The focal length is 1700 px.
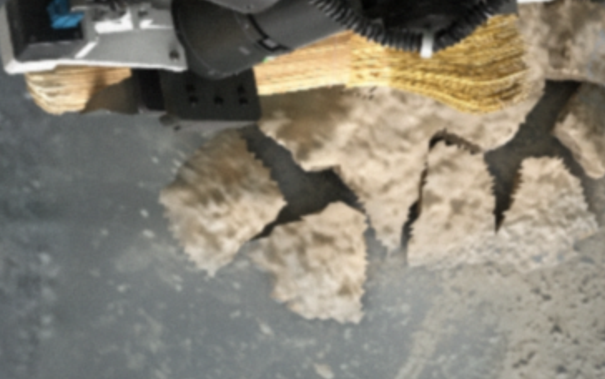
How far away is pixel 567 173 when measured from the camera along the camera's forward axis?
41.80 inches

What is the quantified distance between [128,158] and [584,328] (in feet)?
0.995

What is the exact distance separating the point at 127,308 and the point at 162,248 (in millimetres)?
42

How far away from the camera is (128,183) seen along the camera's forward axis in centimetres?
104.3

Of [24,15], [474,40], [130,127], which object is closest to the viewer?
[24,15]

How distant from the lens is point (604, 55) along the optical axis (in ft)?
3.580

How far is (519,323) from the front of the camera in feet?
3.490

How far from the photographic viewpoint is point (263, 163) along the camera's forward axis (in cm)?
105.7

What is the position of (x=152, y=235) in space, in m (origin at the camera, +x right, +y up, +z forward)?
(-0.092, -0.028, 1.040)

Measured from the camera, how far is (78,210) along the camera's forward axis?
103.6 centimetres

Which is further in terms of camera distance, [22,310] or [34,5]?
[22,310]

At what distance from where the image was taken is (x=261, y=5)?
797mm

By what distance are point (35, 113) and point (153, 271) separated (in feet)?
0.397

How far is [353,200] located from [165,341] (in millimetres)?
146

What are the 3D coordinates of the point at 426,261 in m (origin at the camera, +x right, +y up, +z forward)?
(0.077, -0.045, 1.060)

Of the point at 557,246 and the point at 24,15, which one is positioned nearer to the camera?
the point at 24,15

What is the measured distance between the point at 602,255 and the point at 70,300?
33.4cm

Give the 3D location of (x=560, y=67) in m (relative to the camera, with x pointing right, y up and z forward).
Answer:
(0.162, 0.077, 1.066)

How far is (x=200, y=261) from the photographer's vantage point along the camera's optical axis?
104.1 cm

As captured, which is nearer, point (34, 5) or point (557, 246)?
point (34, 5)

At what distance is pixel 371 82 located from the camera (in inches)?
38.52

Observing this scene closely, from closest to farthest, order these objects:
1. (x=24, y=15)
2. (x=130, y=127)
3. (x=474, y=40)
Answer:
(x=24, y=15)
(x=474, y=40)
(x=130, y=127)

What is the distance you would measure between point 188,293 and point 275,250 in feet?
0.193
